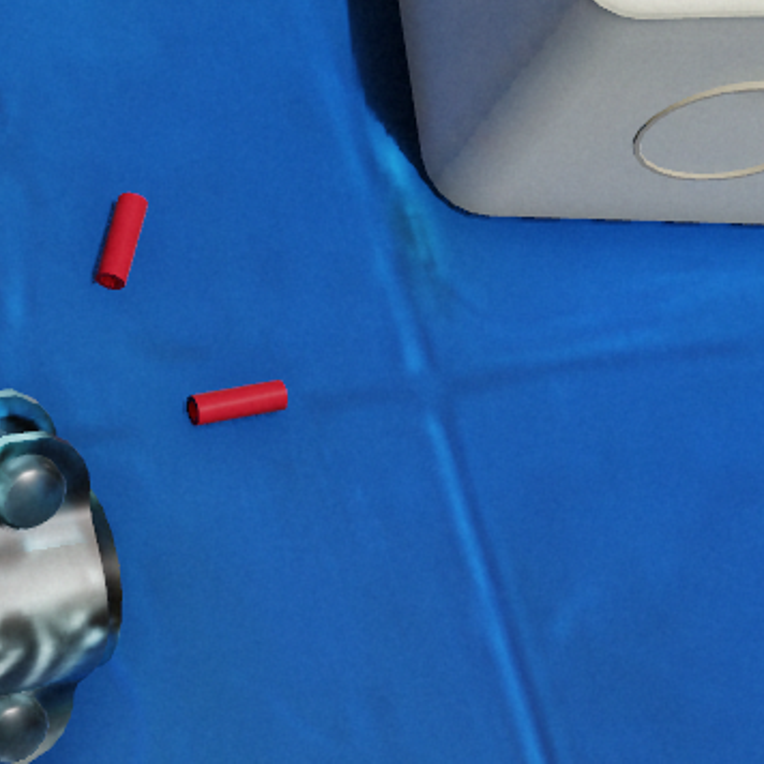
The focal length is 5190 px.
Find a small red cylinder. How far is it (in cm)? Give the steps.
Location: (250, 395)
Edge pixels: (186, 411), (287, 393)
Size in pixels = √((287 − 186)² + (411 − 393)²) = 103 px
True size ≈ 1.0 cm
Depth = focal length × true size ÷ size in pixels = 5190 × 1.0 ÷ 103 = 50.4 cm
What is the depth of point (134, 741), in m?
0.49
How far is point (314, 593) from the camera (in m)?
0.51
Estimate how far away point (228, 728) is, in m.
0.50
